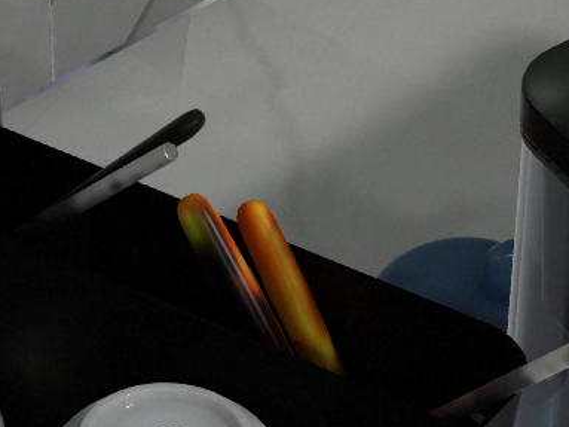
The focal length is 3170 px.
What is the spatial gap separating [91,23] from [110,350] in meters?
0.396

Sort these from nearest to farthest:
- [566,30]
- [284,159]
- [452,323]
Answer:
[452,323], [284,159], [566,30]

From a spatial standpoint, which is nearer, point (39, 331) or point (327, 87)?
point (39, 331)

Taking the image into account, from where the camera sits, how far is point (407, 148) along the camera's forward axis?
55.17 inches

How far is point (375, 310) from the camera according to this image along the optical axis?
3.472 ft

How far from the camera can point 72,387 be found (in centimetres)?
108.9

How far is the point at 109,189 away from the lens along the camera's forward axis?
1.067 metres

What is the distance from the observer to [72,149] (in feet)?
4.578

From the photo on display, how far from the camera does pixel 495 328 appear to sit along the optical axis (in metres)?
1.034

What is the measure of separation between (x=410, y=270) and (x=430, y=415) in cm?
11.2

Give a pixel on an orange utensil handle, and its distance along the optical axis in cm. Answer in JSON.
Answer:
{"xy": [269, 238], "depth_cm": 105.7}

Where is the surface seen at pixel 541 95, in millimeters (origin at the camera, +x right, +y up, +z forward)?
(79, 36, 973)

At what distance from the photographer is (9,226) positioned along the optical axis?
1139 mm

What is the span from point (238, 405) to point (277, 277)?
5.1 centimetres

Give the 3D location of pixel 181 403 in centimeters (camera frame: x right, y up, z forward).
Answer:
(-3.3, -6.1, 102.5)

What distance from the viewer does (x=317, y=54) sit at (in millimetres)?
1461

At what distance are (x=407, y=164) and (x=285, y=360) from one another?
38.2 centimetres

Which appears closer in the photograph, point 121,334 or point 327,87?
point 121,334

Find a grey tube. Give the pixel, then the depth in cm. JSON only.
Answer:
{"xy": [526, 374], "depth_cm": 98.8}
